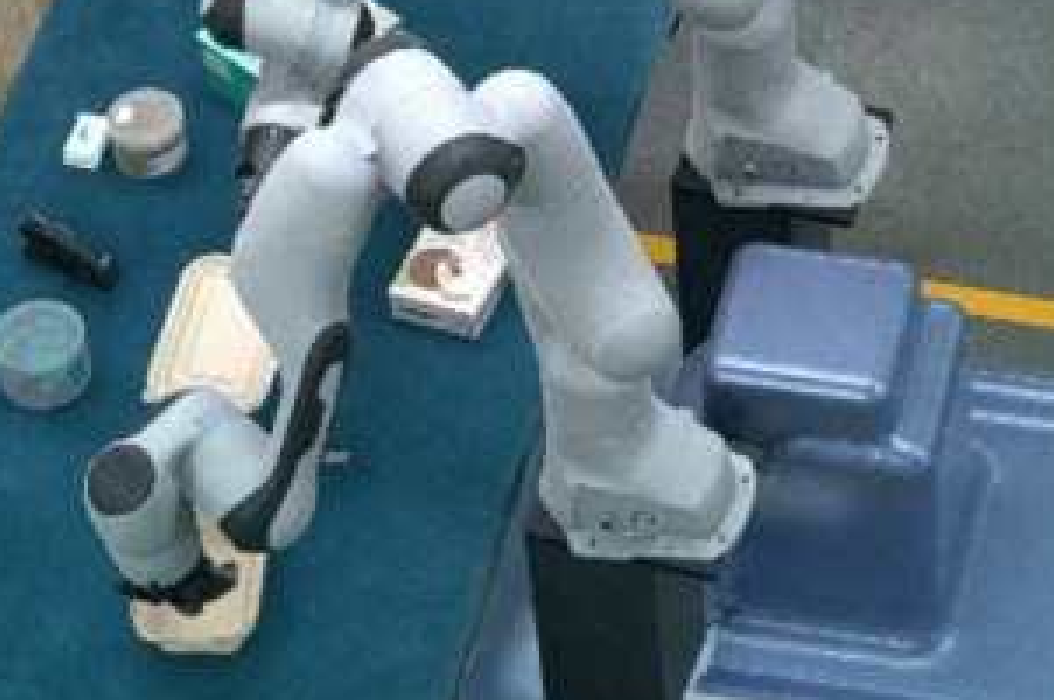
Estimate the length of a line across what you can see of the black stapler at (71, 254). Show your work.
Physical size ~ 12.6 cm
Opposite edges: (18, 228), (120, 279)
Apparent size = sqrt((120 - 18)**2 + (279 - 228)**2) = 114 px
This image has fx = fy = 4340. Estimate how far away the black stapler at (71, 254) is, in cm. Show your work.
Distance = focal length * physical size / apparent size = 4340 * 12.6 / 114 = 479.7 cm
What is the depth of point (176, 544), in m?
4.15
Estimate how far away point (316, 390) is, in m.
4.02
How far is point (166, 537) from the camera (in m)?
4.11
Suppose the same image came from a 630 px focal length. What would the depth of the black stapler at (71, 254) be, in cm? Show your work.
Distance = focal length * physical size / apparent size = 630 * 12.6 / 114 = 69.6 cm
